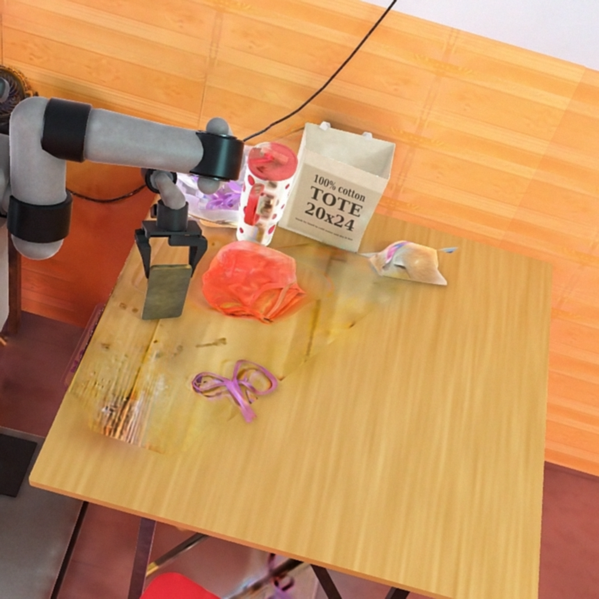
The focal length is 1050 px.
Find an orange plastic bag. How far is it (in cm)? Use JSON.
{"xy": [252, 267], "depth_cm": 214.2}
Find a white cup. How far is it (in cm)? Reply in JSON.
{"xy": [261, 193], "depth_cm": 211.2}
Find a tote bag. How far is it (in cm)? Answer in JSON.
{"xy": [338, 214], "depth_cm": 223.1}
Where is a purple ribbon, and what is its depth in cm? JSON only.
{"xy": [236, 397], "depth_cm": 198.2}
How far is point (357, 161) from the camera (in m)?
2.267
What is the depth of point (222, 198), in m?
2.291
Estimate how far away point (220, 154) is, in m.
1.575
